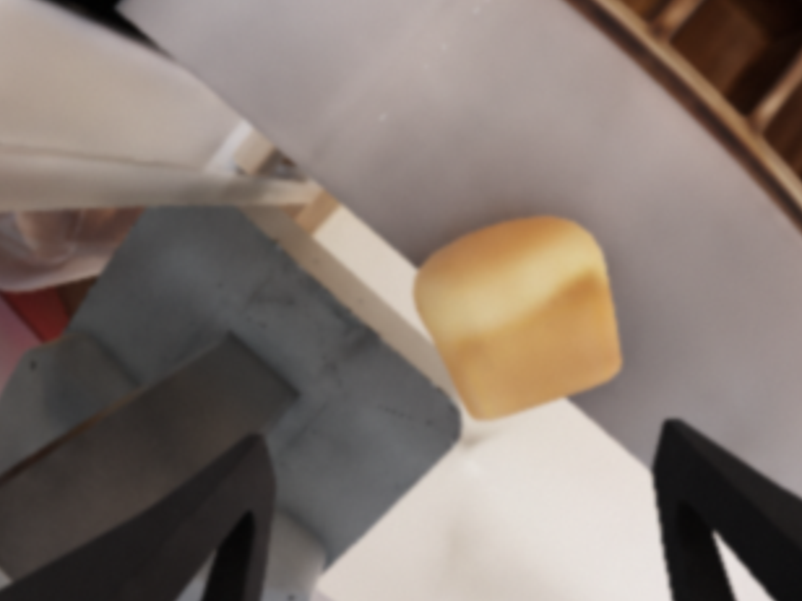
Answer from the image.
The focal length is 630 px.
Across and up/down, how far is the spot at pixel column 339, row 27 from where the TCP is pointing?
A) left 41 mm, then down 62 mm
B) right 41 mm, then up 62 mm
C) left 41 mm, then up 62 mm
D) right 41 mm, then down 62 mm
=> C)
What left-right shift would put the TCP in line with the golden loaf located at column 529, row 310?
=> Right 19 mm
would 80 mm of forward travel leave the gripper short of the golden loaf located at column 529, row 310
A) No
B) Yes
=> A)
